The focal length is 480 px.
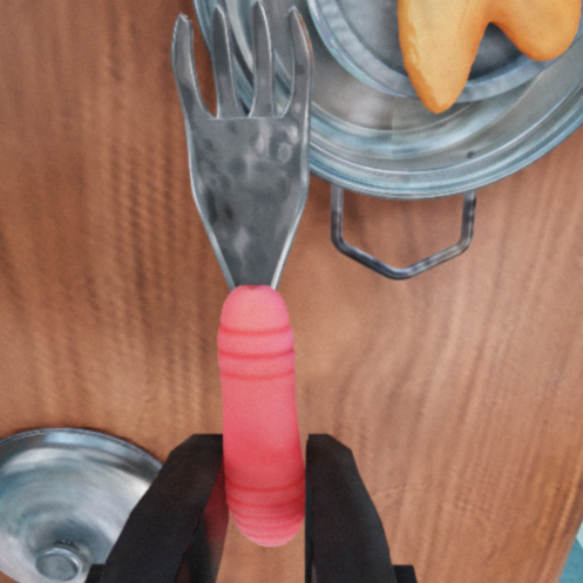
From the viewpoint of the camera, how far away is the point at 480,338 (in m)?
0.167

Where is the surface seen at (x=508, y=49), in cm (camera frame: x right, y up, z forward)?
(5.0, 5.5, 10.8)

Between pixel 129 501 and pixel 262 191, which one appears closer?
pixel 262 191

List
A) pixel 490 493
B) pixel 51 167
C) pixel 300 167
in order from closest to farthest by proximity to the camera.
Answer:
pixel 300 167 < pixel 51 167 < pixel 490 493

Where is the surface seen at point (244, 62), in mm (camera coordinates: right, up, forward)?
(-11, 52, 108)

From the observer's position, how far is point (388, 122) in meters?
0.138

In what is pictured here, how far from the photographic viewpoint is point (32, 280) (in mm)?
157

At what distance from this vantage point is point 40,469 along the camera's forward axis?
176 mm

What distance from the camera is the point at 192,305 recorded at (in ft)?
0.529

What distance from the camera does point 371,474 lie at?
0.192 metres

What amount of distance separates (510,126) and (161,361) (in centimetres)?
13.2

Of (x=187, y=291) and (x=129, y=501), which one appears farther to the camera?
(x=129, y=501)

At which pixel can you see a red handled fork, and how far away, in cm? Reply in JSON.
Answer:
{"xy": [239, 154], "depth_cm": 9.7}

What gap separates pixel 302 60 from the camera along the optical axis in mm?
88

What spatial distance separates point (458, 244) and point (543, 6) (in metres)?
0.056

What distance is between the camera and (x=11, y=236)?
5.95 inches

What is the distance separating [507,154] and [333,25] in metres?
0.052
